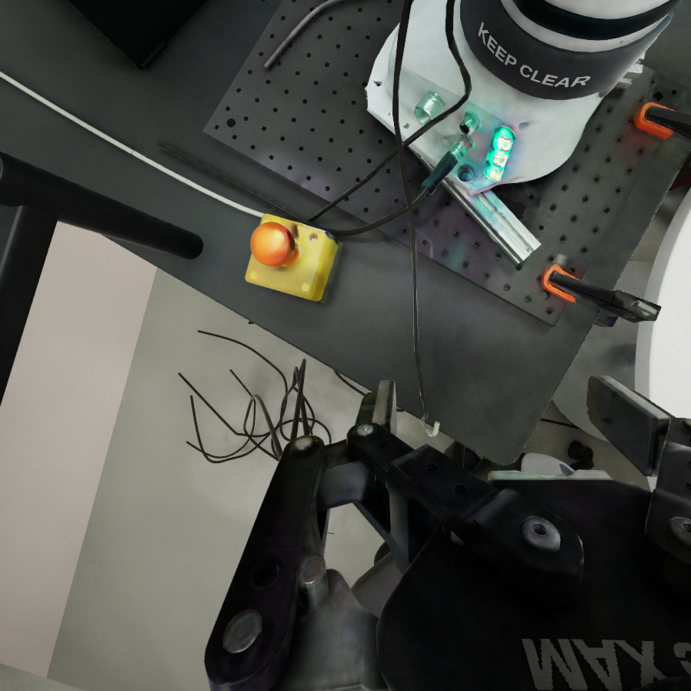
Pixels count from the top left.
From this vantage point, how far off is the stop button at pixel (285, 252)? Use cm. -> From the viewpoint of this photo, the stop button at pixel (285, 252) is 28.8 cm away.
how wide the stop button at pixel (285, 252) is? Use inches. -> Edge to edge, the stop button at pixel (285, 252) spans 2.8 in.
